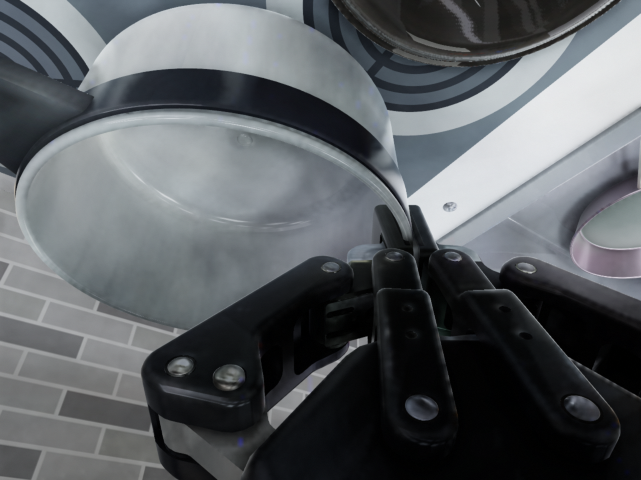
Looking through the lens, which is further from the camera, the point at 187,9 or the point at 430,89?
the point at 430,89

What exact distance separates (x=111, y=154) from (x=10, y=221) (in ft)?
0.351

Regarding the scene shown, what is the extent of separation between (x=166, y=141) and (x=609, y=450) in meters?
0.176

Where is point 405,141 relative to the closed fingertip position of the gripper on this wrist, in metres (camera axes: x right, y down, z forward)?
(0.013, -0.043, 0.049)

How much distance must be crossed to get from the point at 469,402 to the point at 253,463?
40mm

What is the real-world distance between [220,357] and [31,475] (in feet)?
0.582

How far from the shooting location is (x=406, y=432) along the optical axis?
0.071 meters

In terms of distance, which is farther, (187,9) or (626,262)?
(626,262)

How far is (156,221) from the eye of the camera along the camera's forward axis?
0.211 meters

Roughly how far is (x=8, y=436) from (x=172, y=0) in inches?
7.85

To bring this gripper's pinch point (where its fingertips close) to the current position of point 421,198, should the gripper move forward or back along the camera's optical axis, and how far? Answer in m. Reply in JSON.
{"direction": "forward", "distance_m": 0.080}

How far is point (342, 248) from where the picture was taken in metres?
0.206

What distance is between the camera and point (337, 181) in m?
0.207

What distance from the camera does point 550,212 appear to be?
36.3 cm

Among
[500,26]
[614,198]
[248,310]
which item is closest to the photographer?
[248,310]

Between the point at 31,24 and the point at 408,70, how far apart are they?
15.0 cm

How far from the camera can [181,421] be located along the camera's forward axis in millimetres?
86

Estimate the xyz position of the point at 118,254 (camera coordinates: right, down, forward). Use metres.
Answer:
(-0.083, 0.006, 0.189)

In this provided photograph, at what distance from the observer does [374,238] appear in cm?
16.8

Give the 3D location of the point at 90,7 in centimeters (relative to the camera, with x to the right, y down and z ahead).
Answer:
(-8.7, -8.8, 17.5)

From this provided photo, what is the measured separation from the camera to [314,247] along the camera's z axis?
0.218 meters

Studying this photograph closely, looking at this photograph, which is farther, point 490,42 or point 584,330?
point 490,42

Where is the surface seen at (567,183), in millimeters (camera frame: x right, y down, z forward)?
(180, -41, 337)

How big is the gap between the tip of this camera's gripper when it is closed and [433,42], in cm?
6.8

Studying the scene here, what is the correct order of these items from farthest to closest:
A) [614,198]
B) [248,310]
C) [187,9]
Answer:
[614,198] → [187,9] → [248,310]

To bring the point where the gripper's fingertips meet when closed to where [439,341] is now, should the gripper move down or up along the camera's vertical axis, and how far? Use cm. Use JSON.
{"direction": "down", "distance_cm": 2.4}

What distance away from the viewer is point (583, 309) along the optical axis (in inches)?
4.35
